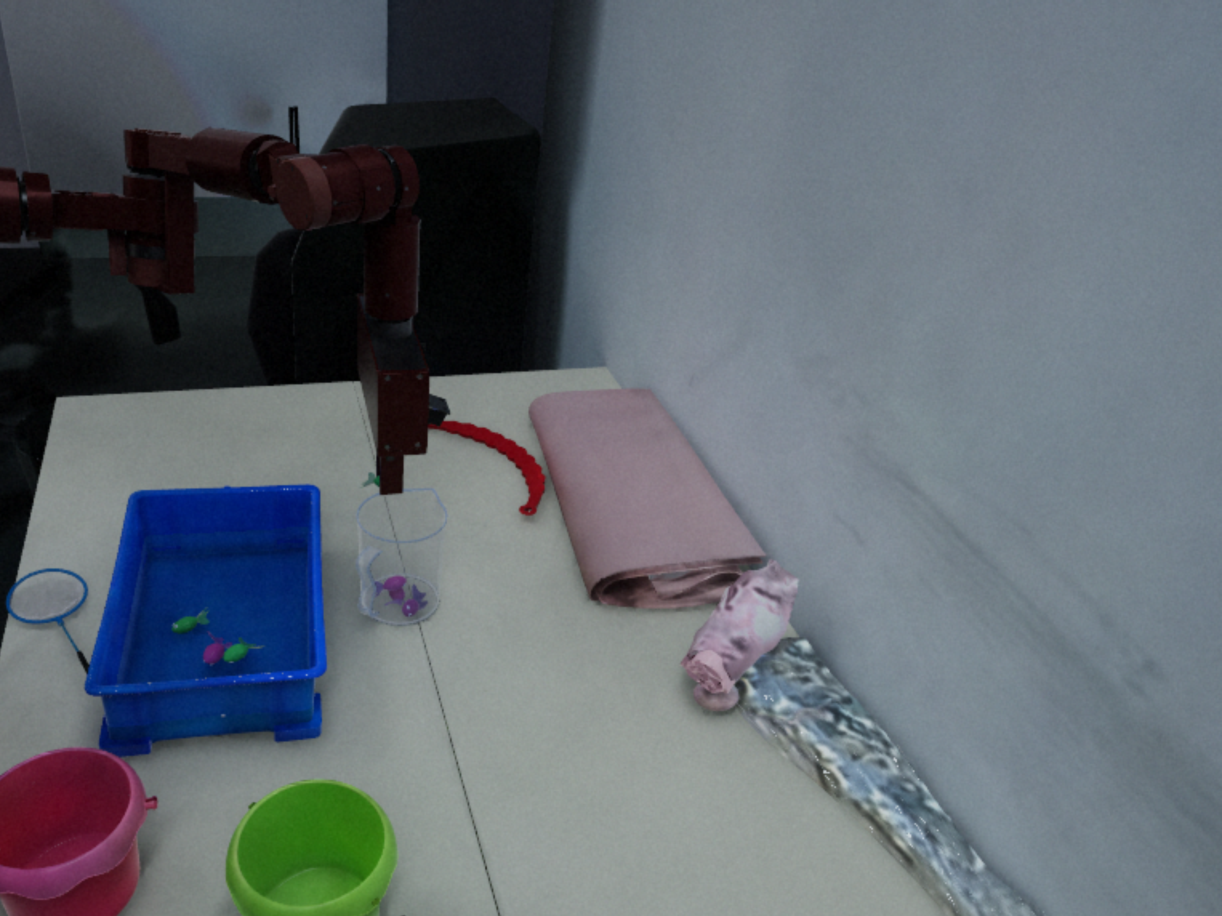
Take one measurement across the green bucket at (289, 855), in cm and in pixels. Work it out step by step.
Actual size ≈ 11.8 cm
Opposite edges: (227, 850), (397, 850)
Size in the image = 397 - 227 = 170 px
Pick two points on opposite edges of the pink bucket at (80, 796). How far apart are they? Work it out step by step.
Actual size ≈ 13.4 cm
Opposite edges: (5, 771), (126, 904)
Size in the image = √((126 - 5)² + (904 - 771)²) = 180 px
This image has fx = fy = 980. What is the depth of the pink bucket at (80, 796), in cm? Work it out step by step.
Distance = focal length × actual size / size in the image = 980 × 13.4 / 180 = 73.0 cm
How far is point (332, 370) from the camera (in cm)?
198.4
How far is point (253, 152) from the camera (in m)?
0.846
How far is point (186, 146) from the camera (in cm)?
93.9
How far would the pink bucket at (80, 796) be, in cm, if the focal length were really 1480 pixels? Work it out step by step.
Distance = focal length × actual size / size in the image = 1480 × 13.4 / 180 = 110.2 cm
